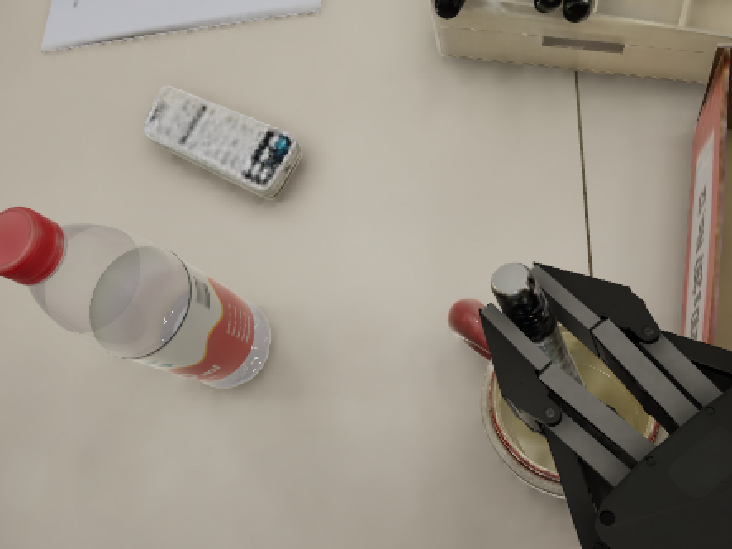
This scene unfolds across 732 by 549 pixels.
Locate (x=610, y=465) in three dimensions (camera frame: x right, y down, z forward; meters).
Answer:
(0.083, 0.065, 0.243)

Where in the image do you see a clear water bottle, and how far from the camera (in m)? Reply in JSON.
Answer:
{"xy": [151, 283], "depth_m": 0.354}

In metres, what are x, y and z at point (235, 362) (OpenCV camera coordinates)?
(-0.085, 0.057, 0.451)

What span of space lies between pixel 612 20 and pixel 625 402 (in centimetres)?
23.4

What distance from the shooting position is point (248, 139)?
0.528m

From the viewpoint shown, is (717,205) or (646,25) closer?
(717,205)

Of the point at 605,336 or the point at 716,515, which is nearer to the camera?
the point at 716,515

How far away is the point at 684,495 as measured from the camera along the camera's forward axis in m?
0.214

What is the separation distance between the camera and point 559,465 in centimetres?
25.1

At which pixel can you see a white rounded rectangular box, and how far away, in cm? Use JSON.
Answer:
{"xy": [256, 146], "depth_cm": 52.4}

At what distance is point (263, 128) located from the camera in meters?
0.528

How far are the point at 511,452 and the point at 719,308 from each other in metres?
0.172

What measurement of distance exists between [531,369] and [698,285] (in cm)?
17.9

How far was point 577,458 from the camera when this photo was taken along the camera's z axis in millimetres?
250

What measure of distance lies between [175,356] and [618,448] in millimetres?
249

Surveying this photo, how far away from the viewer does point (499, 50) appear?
1.648 ft

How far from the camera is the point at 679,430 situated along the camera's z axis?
22.3 centimetres

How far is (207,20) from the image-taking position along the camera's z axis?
1.989ft
